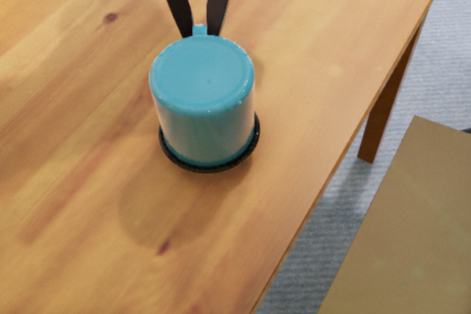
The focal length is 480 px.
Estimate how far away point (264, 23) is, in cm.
53.5
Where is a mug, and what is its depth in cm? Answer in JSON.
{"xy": [188, 71], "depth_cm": 36.4}
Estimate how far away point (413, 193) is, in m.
0.59
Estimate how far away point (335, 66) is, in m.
0.49
